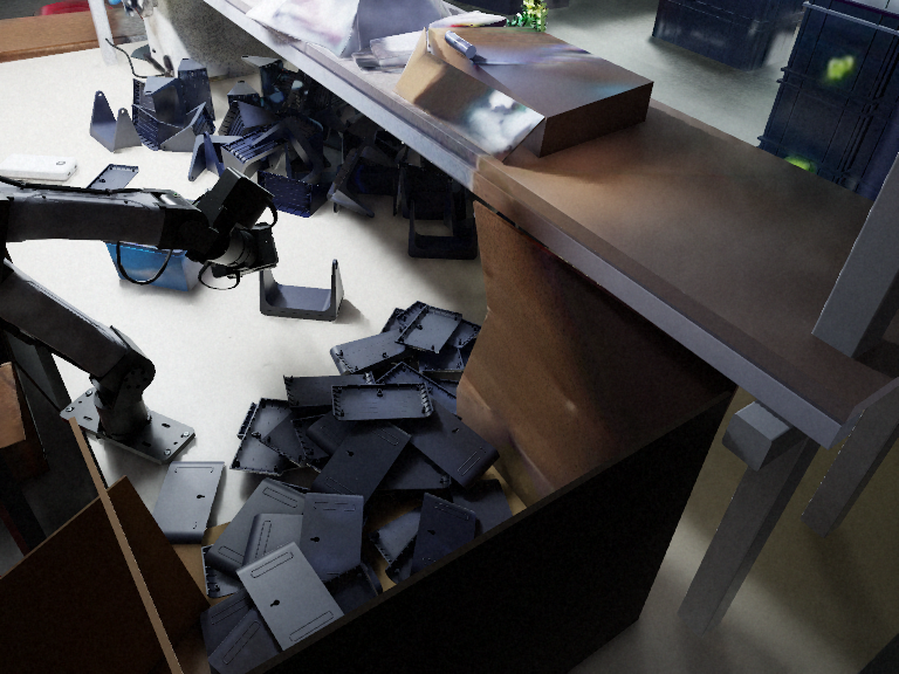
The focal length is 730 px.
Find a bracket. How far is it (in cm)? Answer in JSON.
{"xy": [322, 304], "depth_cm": 128.8}
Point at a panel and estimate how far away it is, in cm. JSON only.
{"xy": [369, 442], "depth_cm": 98.6}
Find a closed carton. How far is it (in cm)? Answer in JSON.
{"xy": [557, 77], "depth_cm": 87.4}
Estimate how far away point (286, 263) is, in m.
1.410
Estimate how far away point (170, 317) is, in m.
1.271
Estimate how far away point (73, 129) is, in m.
1.807
